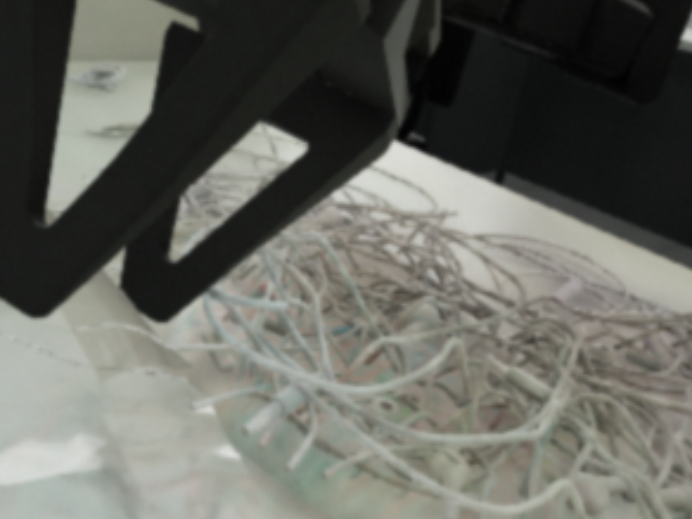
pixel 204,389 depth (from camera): 23.0 cm
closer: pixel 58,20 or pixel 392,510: Pixel 58,20
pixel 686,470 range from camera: 22.3 cm
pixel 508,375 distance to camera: 22.6 cm
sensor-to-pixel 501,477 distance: 20.8 cm
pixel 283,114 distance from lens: 18.0 cm
